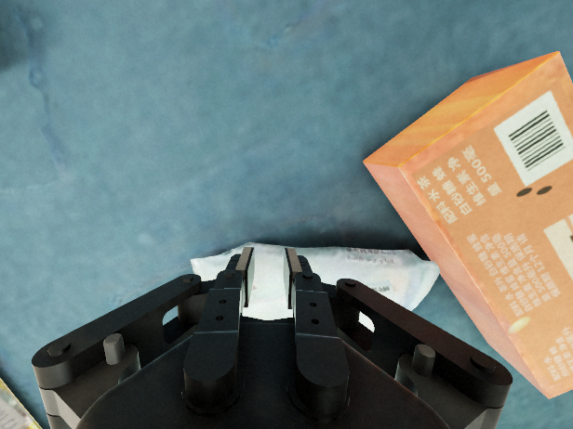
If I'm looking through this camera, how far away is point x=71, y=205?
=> about 7 in
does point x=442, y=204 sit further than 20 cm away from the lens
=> no
